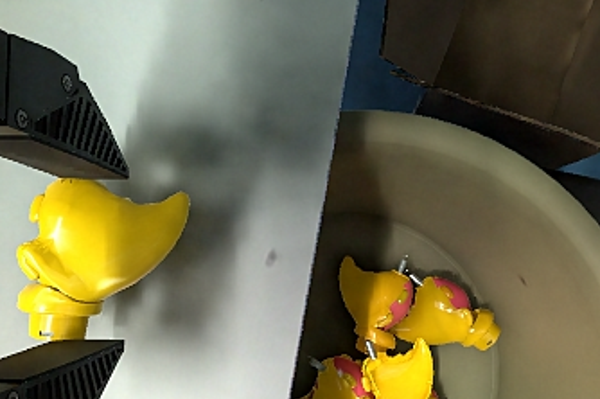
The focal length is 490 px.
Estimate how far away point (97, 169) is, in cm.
18.0
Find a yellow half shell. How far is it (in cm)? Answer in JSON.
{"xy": [74, 247], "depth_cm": 18.8}
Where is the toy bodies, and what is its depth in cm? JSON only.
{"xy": [388, 306], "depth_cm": 36.8}
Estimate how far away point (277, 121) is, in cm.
22.6
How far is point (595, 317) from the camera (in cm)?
27.8
